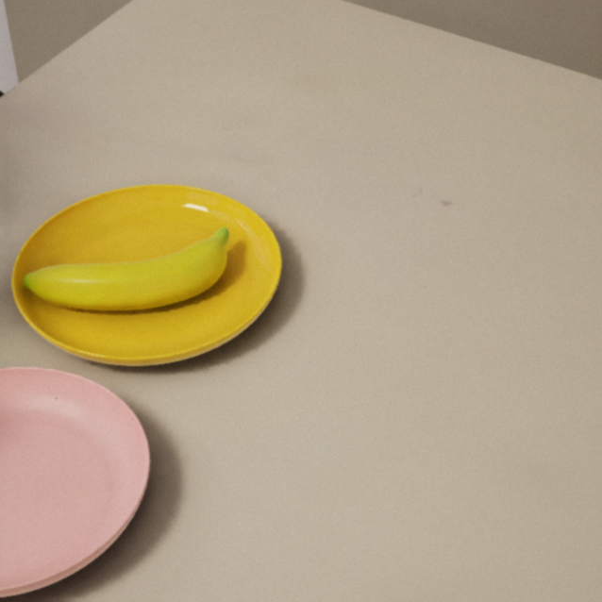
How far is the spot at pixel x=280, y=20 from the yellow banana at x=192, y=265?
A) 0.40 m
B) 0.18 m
A)
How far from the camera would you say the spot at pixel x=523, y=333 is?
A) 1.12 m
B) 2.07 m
A)
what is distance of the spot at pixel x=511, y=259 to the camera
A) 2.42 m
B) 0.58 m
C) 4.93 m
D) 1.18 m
D)
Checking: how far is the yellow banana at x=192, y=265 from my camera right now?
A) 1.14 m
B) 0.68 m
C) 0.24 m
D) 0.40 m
A)
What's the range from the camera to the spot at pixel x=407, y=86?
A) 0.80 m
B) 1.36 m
B)
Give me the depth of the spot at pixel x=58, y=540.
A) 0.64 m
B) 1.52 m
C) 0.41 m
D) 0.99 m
D)
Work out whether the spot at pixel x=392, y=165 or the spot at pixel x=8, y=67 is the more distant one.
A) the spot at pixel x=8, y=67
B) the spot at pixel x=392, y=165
A)
